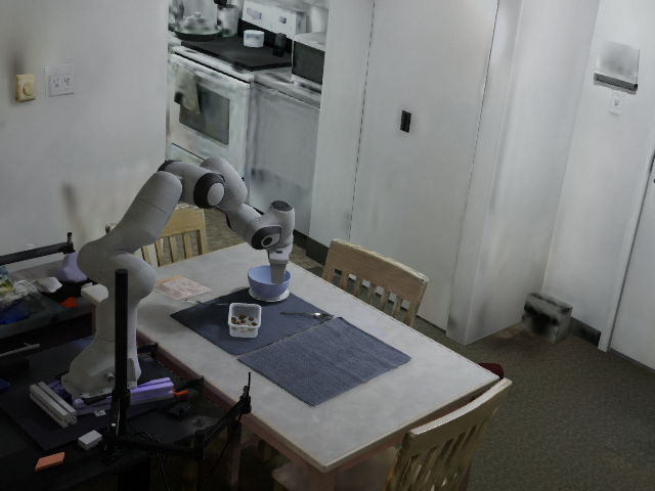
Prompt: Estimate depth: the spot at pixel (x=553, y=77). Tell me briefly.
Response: Approximately 441 cm.

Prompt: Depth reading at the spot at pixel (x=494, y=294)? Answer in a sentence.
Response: That's 475 cm.

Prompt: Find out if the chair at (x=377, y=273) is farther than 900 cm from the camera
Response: No

